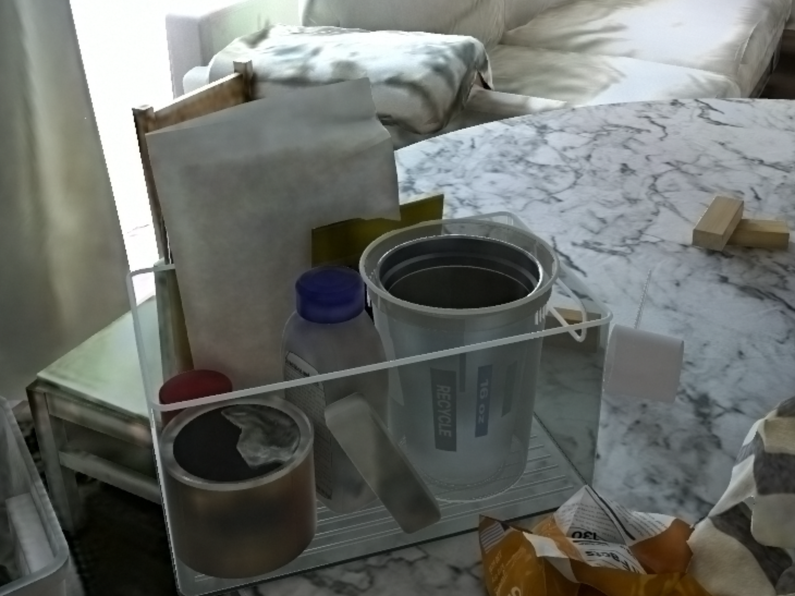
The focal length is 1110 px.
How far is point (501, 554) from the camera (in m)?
0.549
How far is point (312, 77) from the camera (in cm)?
191.0
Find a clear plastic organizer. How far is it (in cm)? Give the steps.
Position in the image: (399, 454)
Edge pixels: (152, 436), (605, 366)
Apparent span = √((605 − 152)² + (436 − 366)²) = 458 px
Real span ≈ 24.7 cm
Distance = focal length × real span ÷ apparent span = 1110 × 24.7 ÷ 458 = 59.9 cm
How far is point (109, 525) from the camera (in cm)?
172.8
